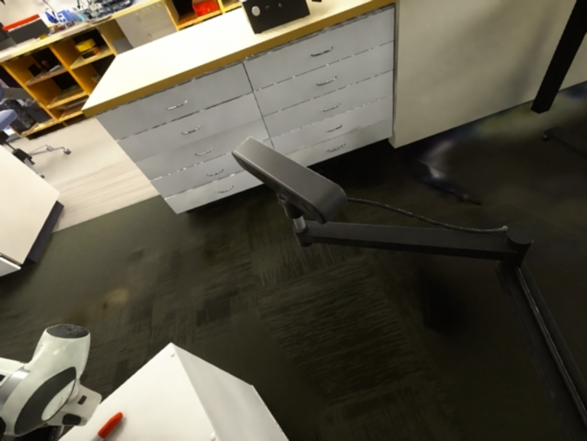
When the point at 45,411 and the point at 413,340 are compared by distance to the camera, the closer is the point at 45,411.
Looking through the camera, the point at 437,298 is about 1215 mm away.
Of the point at 239,300 and the point at 478,335, the one farther from the camera is the point at 239,300.
The depth of the point at 469,328 is 1113 mm.
Between the point at 413,340 and the point at 215,311, the distance is 959 mm.
